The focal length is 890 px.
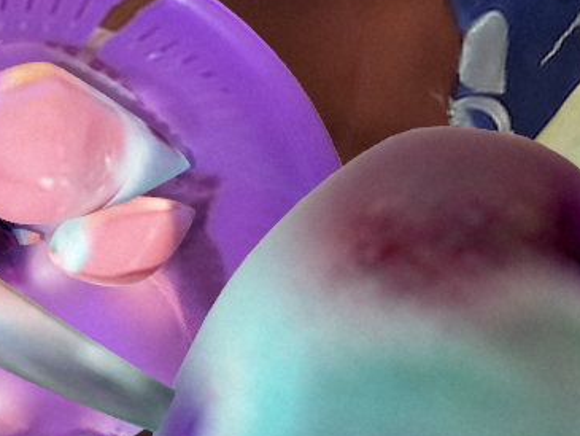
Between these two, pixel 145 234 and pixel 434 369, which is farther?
pixel 145 234

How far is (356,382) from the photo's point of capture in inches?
2.95

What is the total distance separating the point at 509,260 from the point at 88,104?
0.324m

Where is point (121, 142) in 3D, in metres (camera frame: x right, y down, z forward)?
(-0.072, -0.032, 0.384)

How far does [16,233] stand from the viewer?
1.363 feet

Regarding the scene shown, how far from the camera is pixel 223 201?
0.433 metres

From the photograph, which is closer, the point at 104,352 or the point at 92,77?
the point at 104,352

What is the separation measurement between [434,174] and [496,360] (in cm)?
1.8

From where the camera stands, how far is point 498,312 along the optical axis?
0.074 metres

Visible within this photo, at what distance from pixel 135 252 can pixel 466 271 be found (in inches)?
13.13

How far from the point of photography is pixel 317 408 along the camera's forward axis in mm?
76

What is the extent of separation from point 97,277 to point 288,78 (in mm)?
126

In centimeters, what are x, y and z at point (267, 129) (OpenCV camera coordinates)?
(-1.0, -3.8, 38.4)

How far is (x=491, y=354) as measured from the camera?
0.240 ft

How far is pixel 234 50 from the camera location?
35.2 cm

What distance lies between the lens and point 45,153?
0.364 meters

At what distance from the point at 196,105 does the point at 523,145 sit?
1.094 ft

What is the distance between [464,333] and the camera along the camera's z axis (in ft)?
0.241

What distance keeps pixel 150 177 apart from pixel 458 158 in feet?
1.073

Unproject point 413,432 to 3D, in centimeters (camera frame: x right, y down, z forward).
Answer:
(1.0, 1.7, 7.3)

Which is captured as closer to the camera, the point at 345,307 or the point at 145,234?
the point at 345,307
